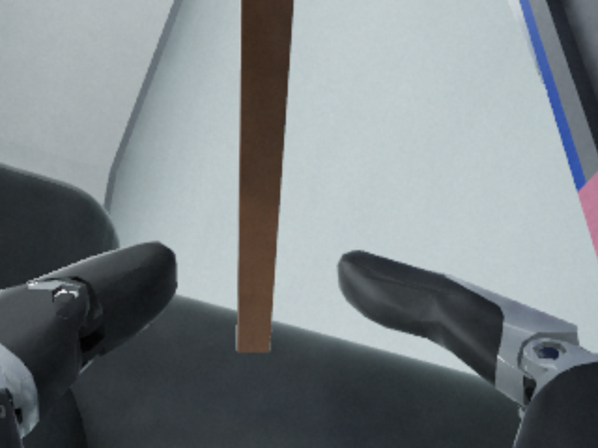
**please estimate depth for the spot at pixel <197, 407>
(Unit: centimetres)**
Around 38.6 cm.

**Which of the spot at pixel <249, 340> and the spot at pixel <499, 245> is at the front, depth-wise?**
The spot at pixel <249, 340>.

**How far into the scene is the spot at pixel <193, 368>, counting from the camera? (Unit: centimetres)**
Around 39.2 cm.

